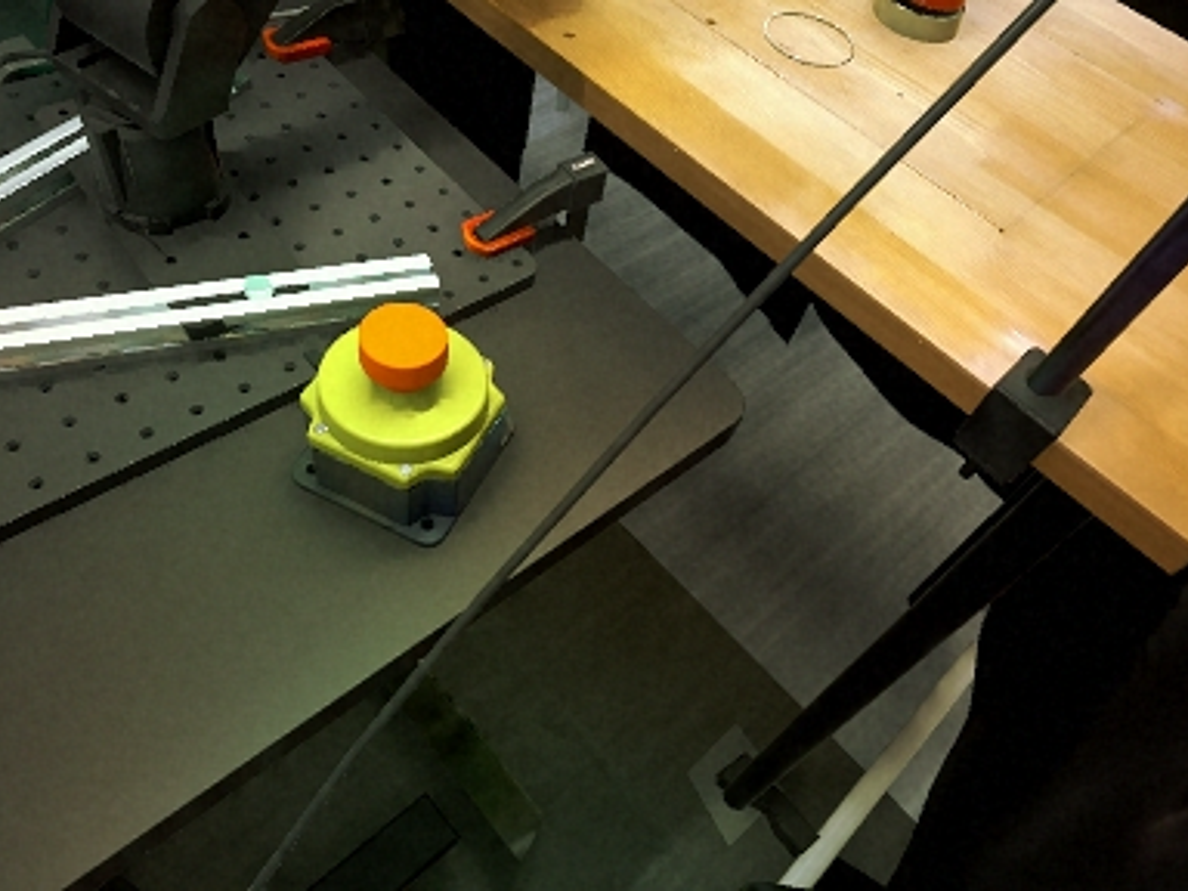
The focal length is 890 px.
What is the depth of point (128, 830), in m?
0.342
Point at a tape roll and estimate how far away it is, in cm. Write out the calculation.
Pixel: (908, 20)
Endpoints: (878, 19), (958, 26)
Apparent size = sqrt((958 - 878)^2 + (26 - 19)^2) = 80 px
Physical size ≈ 6.9 cm
Depth = focal length * physical size / apparent size = 890 * 6.9 / 80 = 76.8 cm
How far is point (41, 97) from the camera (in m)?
0.557
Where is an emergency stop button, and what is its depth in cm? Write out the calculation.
Pixel: (434, 397)
Endpoints: (347, 510), (457, 333)
Apparent size = sqrt((457 - 347)^2 + (510 - 333)^2) = 208 px
Physical size ≈ 10.1 cm
Depth = focal length * physical size / apparent size = 890 * 10.1 / 208 = 43.2 cm
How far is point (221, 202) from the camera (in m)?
0.486
